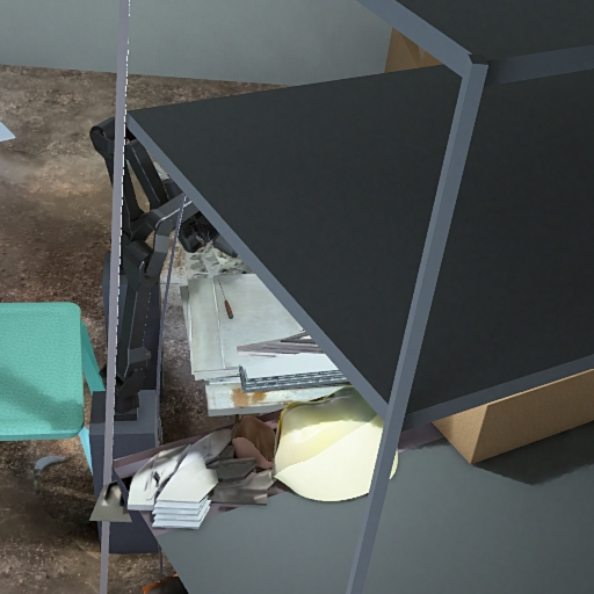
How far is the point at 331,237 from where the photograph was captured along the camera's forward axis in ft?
4.870

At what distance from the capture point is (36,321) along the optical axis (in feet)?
9.419

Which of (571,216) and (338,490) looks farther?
(338,490)

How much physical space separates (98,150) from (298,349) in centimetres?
84.0

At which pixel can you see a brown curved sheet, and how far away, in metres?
(256,446), 2.184 metres

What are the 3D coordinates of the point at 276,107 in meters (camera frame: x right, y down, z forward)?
(-0.031, -0.292, 1.762)

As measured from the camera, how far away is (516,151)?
174.2cm

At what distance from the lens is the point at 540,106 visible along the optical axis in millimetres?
1882

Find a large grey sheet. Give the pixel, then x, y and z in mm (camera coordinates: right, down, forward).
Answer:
(204, 302), at (-223, 13, 2766)

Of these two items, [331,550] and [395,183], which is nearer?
[395,183]

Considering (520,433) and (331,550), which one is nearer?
(331,550)

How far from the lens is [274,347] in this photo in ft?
7.216

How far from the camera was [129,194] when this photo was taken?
279.2cm

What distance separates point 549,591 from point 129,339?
971mm

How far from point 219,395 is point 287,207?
3.578ft

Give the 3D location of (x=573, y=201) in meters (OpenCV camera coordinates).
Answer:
(0.396, -0.137, 1.639)

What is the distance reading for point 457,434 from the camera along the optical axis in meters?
2.264

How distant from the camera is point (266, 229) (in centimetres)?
148.1

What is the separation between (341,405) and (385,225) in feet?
2.489
